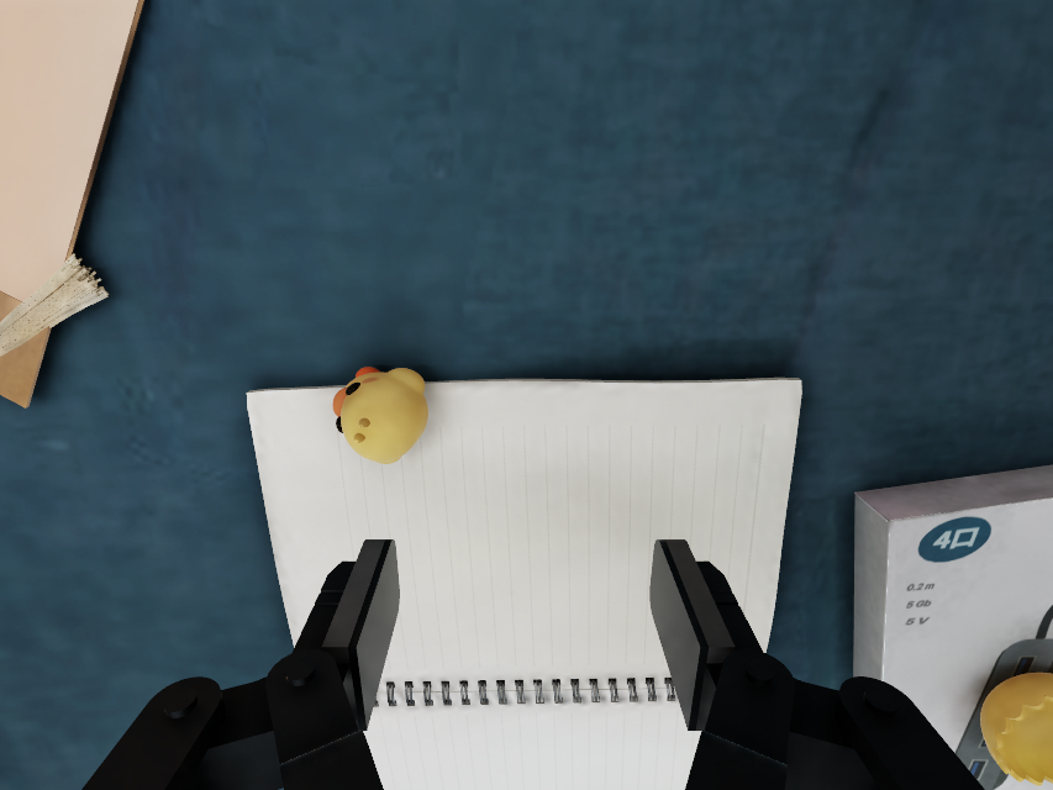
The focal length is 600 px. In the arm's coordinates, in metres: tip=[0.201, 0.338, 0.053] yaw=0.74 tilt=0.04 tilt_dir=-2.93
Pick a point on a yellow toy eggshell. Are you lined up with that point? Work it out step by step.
Yellow toy eggshell: pixel (1017, 712)
Going straight down, the gripper lands at: (529, 434)
Offset right in the image ≈ 0.183 m
Offset up in the image ≈ -0.096 m
Image right, in the arm's axes = (cos(yaw), sin(yaw)) = (cos(0.74), sin(0.74)) = (0.738, 0.674)
Image up, in the arm's axes = (-sin(yaw), cos(yaw)) = (-0.674, 0.738)
Move = offset right * image right + offset up * image up = 0.183 * (0.738, 0.674) + (-0.096) * (-0.674, 0.738) = (0.200, 0.052) m
New position = tip + move = (0.201, 0.338) + (0.200, 0.052) = (0.401, 0.390) m
Distance to move = sqrt(0.200^2 + 0.052^2) = 0.207 m
Lined up (within 0.02 m)? 0.207 >= 0.02, so no
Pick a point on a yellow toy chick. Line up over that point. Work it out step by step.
Yellow toy chick: pixel (383, 431)
Going straight down, the gripper lands at: (529, 434)
Offset right in the image ≈ -0.049 m
Offset up in the image ≈ 0.013 m
Image right, in the arm's axes = (cos(yaw), sin(yaw)) = (cos(0.74), sin(0.74)) = (0.738, 0.674)
Image up, in the arm's axes = (-sin(yaw), cos(yaw)) = (-0.674, 0.738)
Move = offset right * image right + offset up * image up = -0.049 * (0.738, 0.674) + 0.013 * (-0.674, 0.738) = (-0.045, -0.023) m
New position = tip + move = (0.201, 0.338) + (-0.045, -0.023) = (0.156, 0.315) m
Distance to move = sqrt((-0.045)^2 + (-0.023)^2) = 0.051 m
Lined up to begin with (within 0.02 m)? 0.051 >= 0.02, so no
